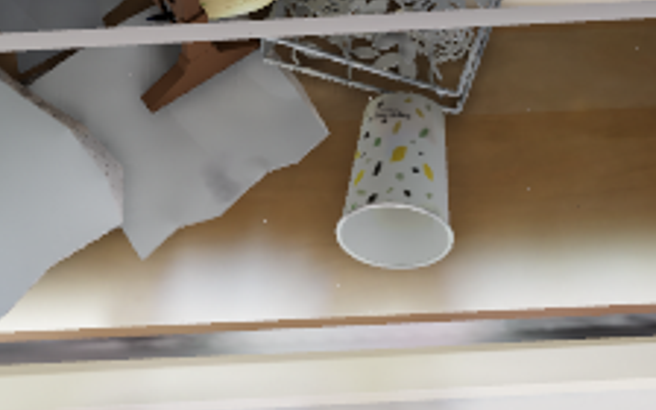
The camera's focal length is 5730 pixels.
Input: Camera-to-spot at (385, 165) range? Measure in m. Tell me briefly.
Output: The depth of the spot at (385, 165) is 4.22 m.
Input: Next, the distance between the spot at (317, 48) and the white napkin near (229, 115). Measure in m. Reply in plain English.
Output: Straight-line distance, the spot at (317, 48) to the white napkin near (229, 115): 0.09 m.
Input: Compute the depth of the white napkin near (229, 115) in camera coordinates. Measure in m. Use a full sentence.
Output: The distance between the camera and the white napkin near (229, 115) comes out to 4.33 m.
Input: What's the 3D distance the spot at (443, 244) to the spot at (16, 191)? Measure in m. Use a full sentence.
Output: The spot at (443, 244) and the spot at (16, 191) sit about 0.32 m from each other.
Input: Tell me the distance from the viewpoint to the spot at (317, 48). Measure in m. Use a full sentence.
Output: Looking through the camera, the spot at (317, 48) is about 4.35 m away.
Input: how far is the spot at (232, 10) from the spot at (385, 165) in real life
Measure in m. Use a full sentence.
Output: The spot at (385, 165) and the spot at (232, 10) sit about 0.18 m from each other.
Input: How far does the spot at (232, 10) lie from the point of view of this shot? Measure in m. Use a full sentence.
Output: The distance from the camera to the spot at (232, 10) is 4.30 m.
